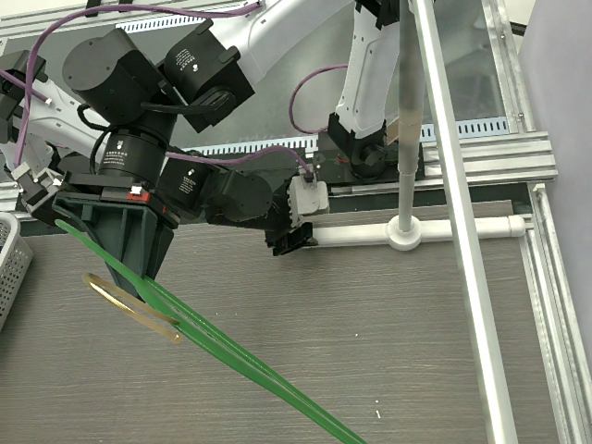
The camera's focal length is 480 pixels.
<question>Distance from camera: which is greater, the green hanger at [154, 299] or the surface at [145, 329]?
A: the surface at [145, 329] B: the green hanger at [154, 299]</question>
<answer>A</answer>
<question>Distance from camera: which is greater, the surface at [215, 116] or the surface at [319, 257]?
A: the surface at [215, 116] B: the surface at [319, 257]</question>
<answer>B</answer>
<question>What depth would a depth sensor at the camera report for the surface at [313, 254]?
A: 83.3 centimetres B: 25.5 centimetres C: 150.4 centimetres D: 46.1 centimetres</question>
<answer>A</answer>
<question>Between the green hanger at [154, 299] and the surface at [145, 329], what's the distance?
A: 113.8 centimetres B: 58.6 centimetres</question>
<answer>B</answer>
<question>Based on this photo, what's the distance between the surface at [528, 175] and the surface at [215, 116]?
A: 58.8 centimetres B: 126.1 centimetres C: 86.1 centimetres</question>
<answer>A</answer>
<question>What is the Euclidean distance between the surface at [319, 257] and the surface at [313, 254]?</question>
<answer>1.3 centimetres</answer>
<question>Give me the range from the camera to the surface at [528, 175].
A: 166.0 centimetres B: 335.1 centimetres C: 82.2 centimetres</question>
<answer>C</answer>
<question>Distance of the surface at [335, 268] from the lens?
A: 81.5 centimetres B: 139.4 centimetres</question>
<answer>A</answer>
